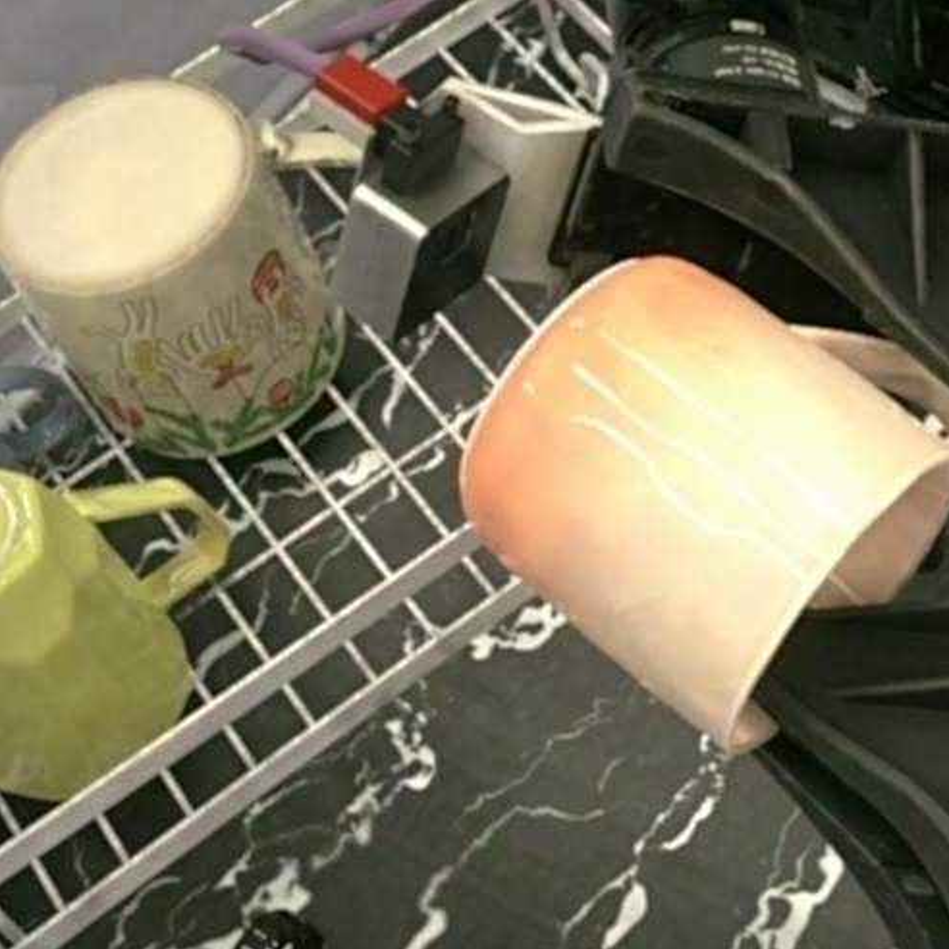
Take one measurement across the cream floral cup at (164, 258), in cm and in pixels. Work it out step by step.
Physical size: about 14.4 cm
Edge pixels: (145, 449), (182, 79)
Size in pixels = sqrt((182 - 145)^2 + (449 - 79)^2) = 372 px
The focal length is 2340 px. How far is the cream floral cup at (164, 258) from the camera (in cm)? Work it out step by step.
Depth = focal length * physical size / size in pixels = 2340 * 14.4 / 372 = 90.6 cm
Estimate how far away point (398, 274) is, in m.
0.600
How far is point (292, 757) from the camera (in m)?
0.824
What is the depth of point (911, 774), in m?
0.549
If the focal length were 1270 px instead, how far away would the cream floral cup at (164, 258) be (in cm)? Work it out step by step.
Depth = focal length * physical size / size in pixels = 1270 * 14.4 / 372 = 49.2 cm
